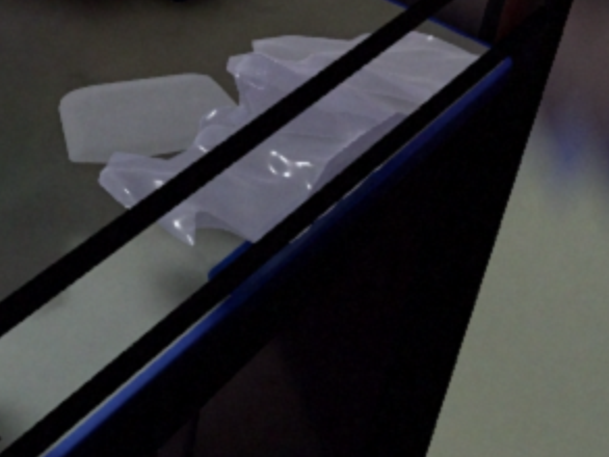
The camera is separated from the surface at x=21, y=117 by 1.010 metres.
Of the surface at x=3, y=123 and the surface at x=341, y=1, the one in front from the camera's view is the surface at x=3, y=123.
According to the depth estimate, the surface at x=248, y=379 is 1.624 metres from the camera.
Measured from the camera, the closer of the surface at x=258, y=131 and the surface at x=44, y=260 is the surface at x=258, y=131.
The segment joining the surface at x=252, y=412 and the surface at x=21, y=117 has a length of 0.725 metres.
